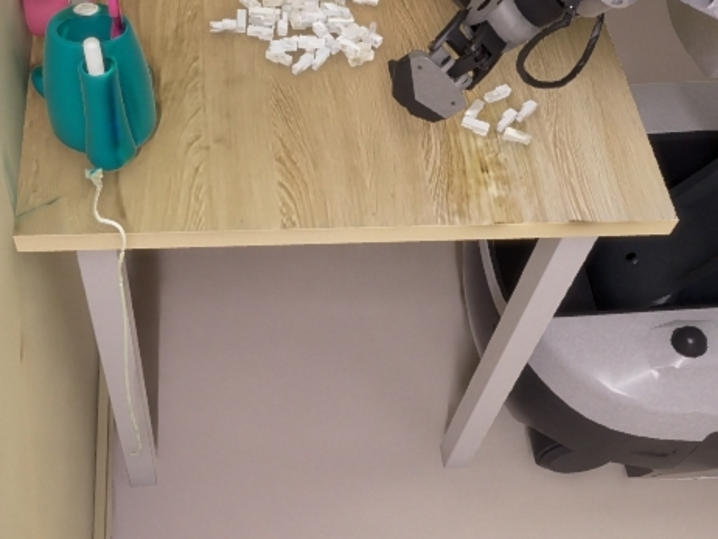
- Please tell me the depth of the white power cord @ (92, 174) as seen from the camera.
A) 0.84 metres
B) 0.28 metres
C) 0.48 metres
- A)
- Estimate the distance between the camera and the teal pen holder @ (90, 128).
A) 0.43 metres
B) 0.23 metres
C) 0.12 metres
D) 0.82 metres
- D)
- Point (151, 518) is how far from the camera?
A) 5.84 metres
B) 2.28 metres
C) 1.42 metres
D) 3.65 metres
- C)
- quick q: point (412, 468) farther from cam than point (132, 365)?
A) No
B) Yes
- B)
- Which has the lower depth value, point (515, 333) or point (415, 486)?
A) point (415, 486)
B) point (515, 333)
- B)
